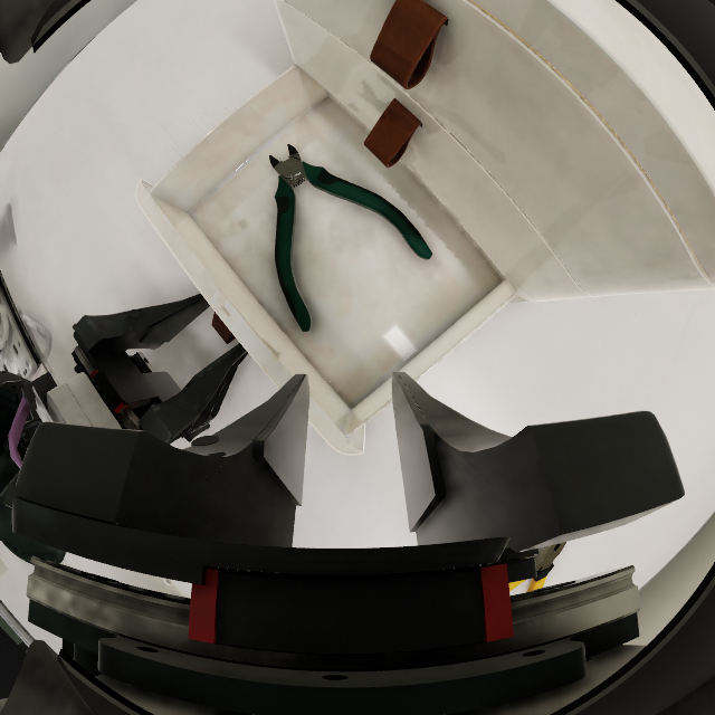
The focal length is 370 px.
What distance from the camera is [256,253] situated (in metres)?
0.301

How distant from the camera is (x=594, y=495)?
0.103 ft

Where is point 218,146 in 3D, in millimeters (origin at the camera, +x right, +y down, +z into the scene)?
(-112, -170, 247)

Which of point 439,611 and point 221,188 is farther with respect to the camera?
point 221,188

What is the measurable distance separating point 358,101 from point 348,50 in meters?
0.048

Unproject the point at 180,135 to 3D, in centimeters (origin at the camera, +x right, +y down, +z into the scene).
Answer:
(-18.3, -22.9, 29.9)

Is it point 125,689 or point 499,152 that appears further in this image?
point 499,152

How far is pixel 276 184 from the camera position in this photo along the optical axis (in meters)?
0.294

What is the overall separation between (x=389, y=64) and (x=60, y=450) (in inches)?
5.91

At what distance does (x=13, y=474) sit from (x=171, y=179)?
0.244 metres

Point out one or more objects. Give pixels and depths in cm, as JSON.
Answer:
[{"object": "green handled cutting pliers", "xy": [284, 194], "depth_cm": 28.0}]

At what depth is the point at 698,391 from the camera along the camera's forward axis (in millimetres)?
305

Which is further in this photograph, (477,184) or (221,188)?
(221,188)

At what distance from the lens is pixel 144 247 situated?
31.4cm

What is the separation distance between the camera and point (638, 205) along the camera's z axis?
8.1cm

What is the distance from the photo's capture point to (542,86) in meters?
0.078

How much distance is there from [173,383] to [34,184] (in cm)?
37.1

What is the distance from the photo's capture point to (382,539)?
336mm
